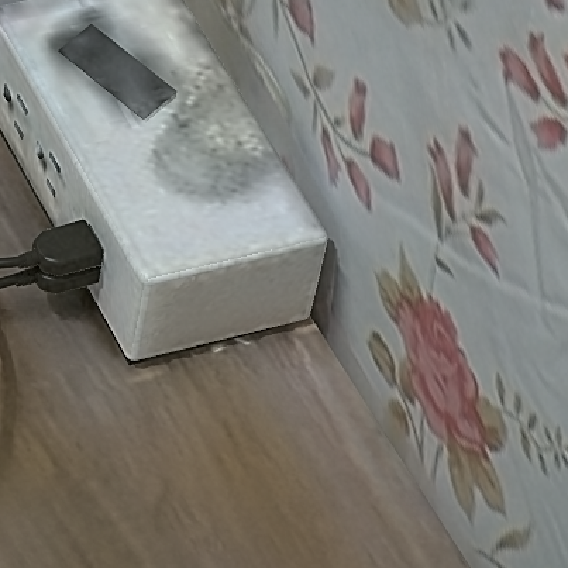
Q1. How far is the black plug at x=81, y=243 from me, looking through this camera?
A1. 1.28m

Q2. How far are the black plug at x=81, y=243 and the spot at x=255, y=361 from each other?
A2. 0.07m

Q3. Quick one: depth of the spot at x=119, y=330?
A3. 1.28m

Q4. Please tell me the depth of the white power strip at x=169, y=224 as seen from the camera.
A4. 1.27m

Q5. What's the distance from my viewpoint to the spot at x=474, y=495?
A5. 1.23m

Q6. I'd like the distance from the camera to the spot at x=255, y=361.
A6. 1.30m

